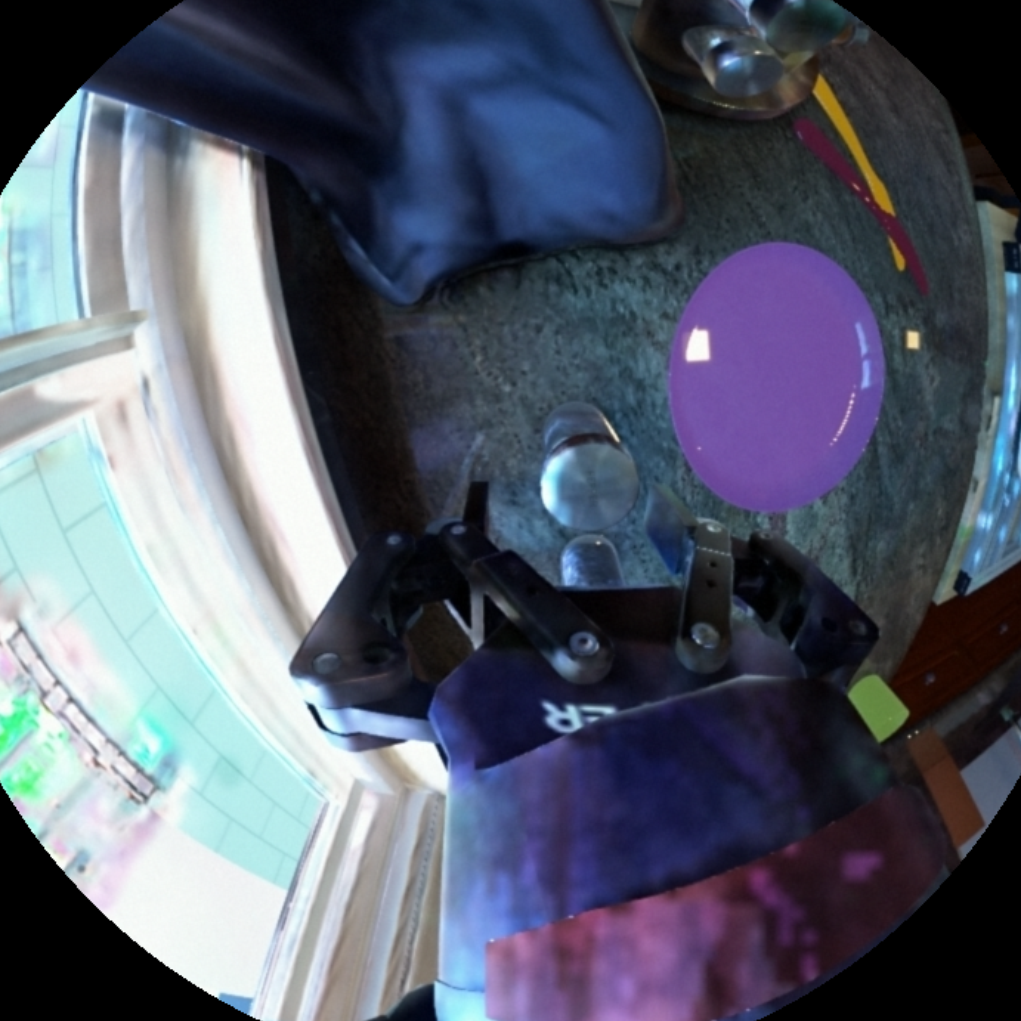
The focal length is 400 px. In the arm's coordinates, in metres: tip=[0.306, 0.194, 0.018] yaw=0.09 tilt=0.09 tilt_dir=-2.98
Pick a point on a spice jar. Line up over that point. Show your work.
Spice jar: at (729, 87)
Where the gripper would land: (566, 491)
Offset right in the image ≈ 0.083 m
Offset up in the image ≈ 0.220 m
Image right, in the arm's axes = (cos(yaw), sin(yaw)) = (cos(0.09), sin(0.09)) = (0.996, 0.090)
Image up, in the arm's axes = (-sin(yaw), cos(yaw)) = (-0.090, 0.996)
Move = offset right × image right + offset up × image up = 0.083 × (0.996, 0.090) + 0.220 × (-0.090, 0.996) = (0.063, 0.227) m
New position = tip + move = (0.306, 0.194) + (0.063, 0.227) = (0.369, 0.421) m
Length of the move = √(0.063² + 0.227²) = 0.236 m
Lined up before moving (within 0.02 m)? 0.236 ≥ 0.02, so no
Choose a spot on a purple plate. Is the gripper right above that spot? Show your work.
Purple plate: at (786, 399)
Where the gripper would land: (566, 491)
Offset right in the image ≈ 0.165 m
Offset up in the image ≈ 0.038 m
Image right, in the arm's axes = (cos(yaw), sin(yaw)) = (cos(0.09), sin(0.09)) = (0.996, 0.090)
Image up, in the arm's axes = (-sin(yaw), cos(yaw)) = (-0.090, 0.996)
Move = offset right × image right + offset up × image up = 0.165 × (0.996, 0.090) + 0.038 × (-0.090, 0.996) = (0.161, 0.053) m
New position = tip + move = (0.306, 0.194) + (0.161, 0.053) = (0.467, 0.247) m
Length of the move = √(0.161² + 0.053²) = 0.169 m
Lined up (within 0.02 m)? 0.169 ≥ 0.02, so no
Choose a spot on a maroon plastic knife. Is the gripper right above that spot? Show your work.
Maroon plastic knife: at (844, 179)
Where the gripper would land: (566, 491)
Offset right in the image ≈ 0.206 m
Offset up in the image ≈ 0.217 m
Image right, in the arm's axes = (cos(yaw), sin(yaw)) = (cos(0.09), sin(0.09)) = (0.996, 0.090)
Image up, in the arm's axes = (-sin(yaw), cos(yaw)) = (-0.090, 0.996)
Move = offset right × image right + offset up × image up = 0.206 × (0.996, 0.090) + 0.217 × (-0.090, 0.996) = (0.186, 0.235) m
New position = tip + move = (0.306, 0.194) + (0.186, 0.235) = (0.492, 0.429) m
Length of the move = √(0.186² + 0.235²) = 0.300 m
Lined up (within 0.02 m)? 0.300 ≥ 0.02, so no
